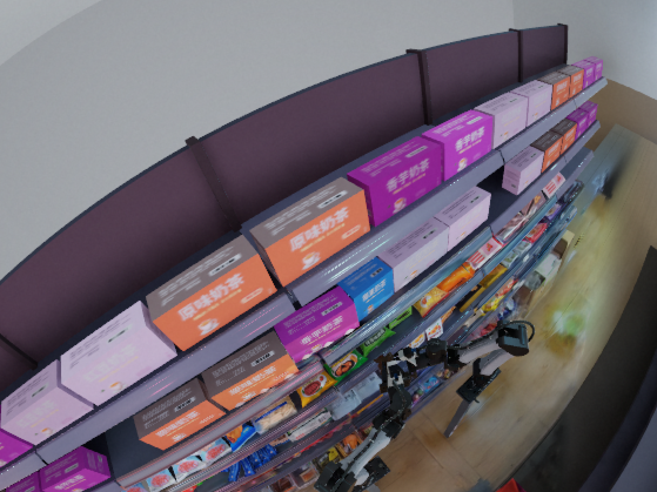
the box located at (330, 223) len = 0.294 m
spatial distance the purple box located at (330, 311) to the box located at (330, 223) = 0.332 m
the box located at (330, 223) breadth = 0.161 m
